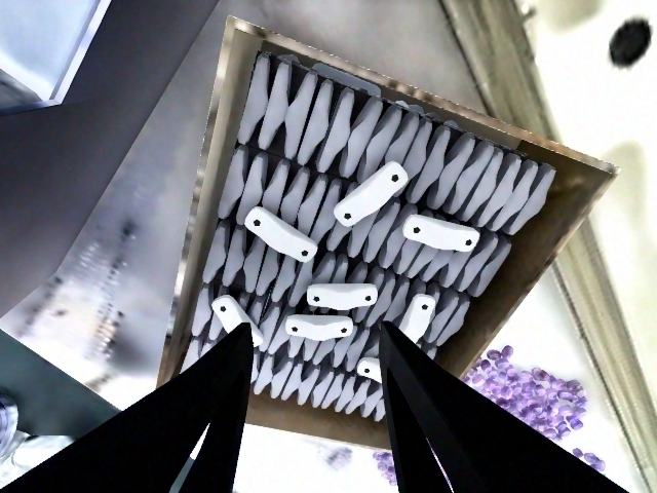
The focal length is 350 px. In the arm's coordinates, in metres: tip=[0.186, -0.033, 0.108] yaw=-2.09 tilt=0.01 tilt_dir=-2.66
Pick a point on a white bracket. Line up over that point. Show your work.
White bracket: at (324, 299)
Going straight down, the gripper lands at: (316, 281)
Offset right in the picture ≈ 0.003 m
Offset up in the picture ≈ -0.005 m
Picture right, in the arm's axes = (cos(yaw), sin(yaw)) = (cos(-2.09), sin(-2.09)) = (-0.496, -0.868)
Picture up, in the arm's axes = (-sin(yaw), cos(yaw)) = (0.868, -0.496)
Move = offset right × picture right + offset up × picture up = 0.003 × (-0.496, -0.868) + (-0.005) × (0.868, -0.496) = (-0.006, 0.000) m
Target = tip + move = (0.186, -0.033) + (-0.006, 0.000) = (0.180, -0.033) m
Distance to move = √((-0.006)² + 0.000²) = 0.006 m
Lined up to begin with (within 0.02 m)? 0.006 < 0.02, so yes
